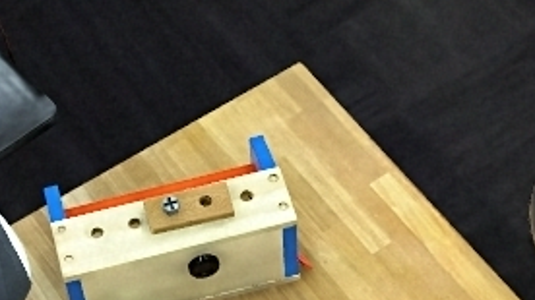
Along its longest axis, the wooden block at pixel <190, 204> measures 0.09 meters.
